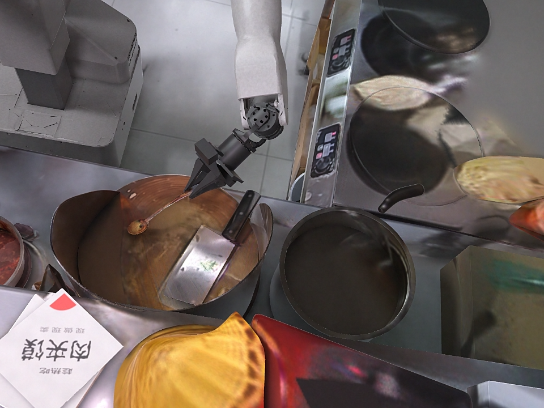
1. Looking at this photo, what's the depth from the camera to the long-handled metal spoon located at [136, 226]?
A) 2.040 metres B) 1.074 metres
B)
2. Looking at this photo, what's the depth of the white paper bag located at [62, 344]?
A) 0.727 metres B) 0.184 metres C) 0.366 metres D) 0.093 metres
A)
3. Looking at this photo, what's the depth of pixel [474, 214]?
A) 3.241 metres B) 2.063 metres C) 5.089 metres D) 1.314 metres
D)
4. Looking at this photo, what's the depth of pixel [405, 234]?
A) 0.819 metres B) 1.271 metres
B)
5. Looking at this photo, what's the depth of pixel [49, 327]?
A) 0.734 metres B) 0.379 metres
A)
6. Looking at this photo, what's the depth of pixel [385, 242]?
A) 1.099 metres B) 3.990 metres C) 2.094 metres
A)
